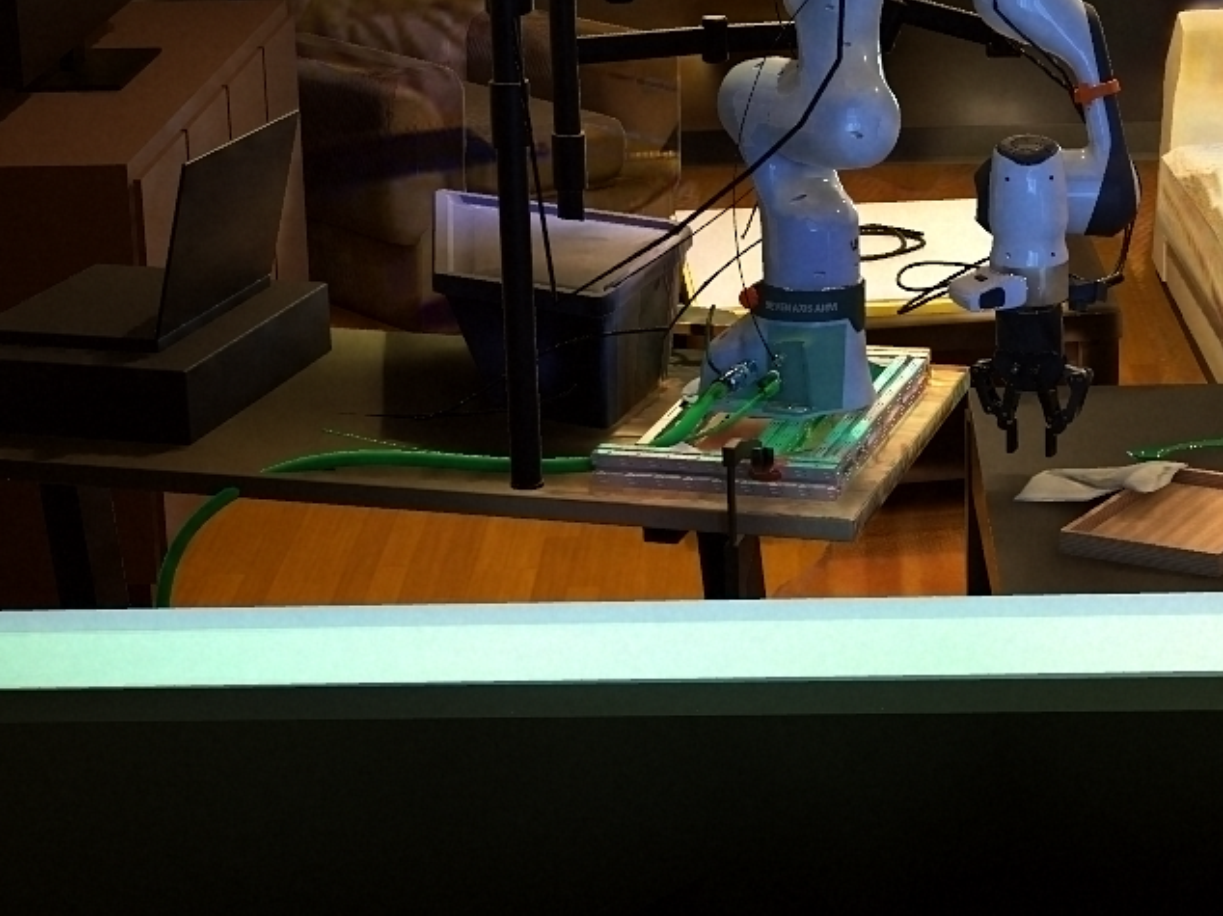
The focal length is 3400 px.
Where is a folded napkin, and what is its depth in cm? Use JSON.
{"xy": [1054, 484], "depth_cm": 380.4}
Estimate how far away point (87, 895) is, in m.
2.60
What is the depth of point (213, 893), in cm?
259.5
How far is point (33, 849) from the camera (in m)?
2.59
